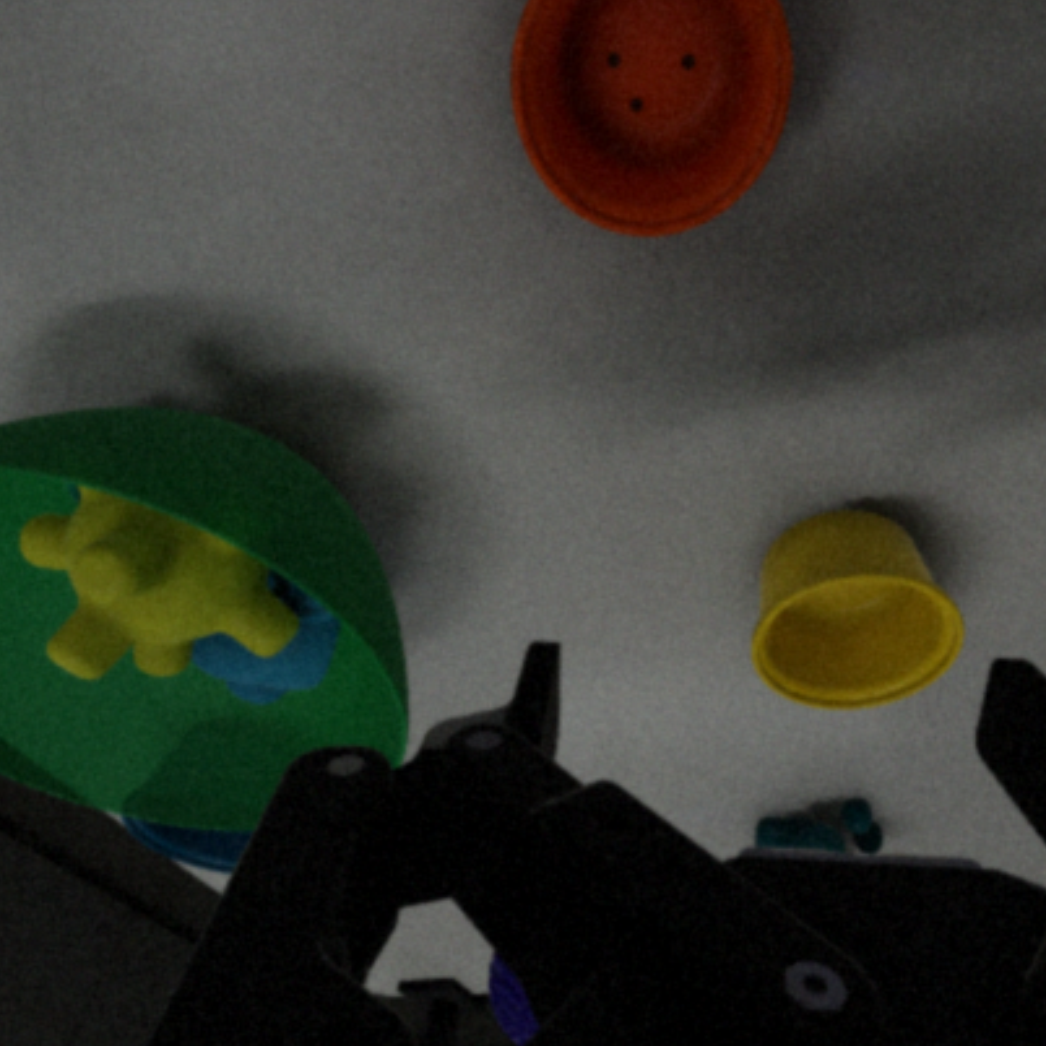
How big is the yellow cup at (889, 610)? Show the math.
Actual size ≈ 5.8 cm
Opposite edges: (759, 610), (960, 610)
Apparent size = 960 - 759 = 201 px
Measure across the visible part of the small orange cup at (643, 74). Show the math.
Actual size ≈ 5.4 cm
Opposite edges: (509, 74), (793, 74)
Apparent size = 793 - 509 = 284 px
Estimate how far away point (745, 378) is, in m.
0.22
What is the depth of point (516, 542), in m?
0.27
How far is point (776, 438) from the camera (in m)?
0.24
